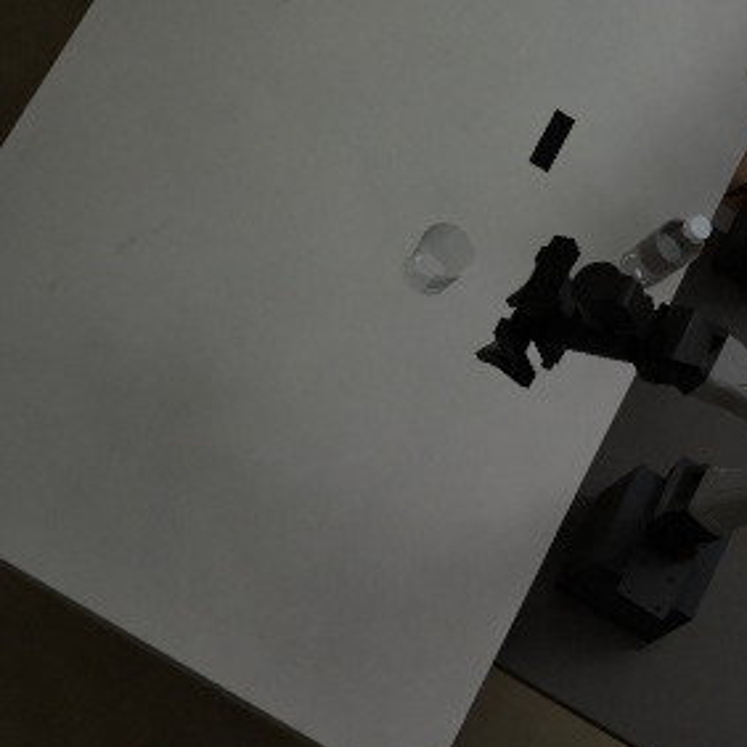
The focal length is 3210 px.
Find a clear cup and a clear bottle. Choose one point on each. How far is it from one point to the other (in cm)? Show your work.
Clear cup: at (441, 268), depth ≈ 381.8 cm
Clear bottle: at (671, 245), depth ≈ 380.7 cm
Difference in the image plane ≈ 27.6 cm
Depth difference = 381.8 - 380.7 = 1.1 cm
Distance = sqrt(difference in the image plane^2 + depth difference^2) = sqrt(27.6^2 + 1.1^2) = 27.6 cm
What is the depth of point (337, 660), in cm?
362.7
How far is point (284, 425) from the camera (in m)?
3.688
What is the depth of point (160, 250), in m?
3.691
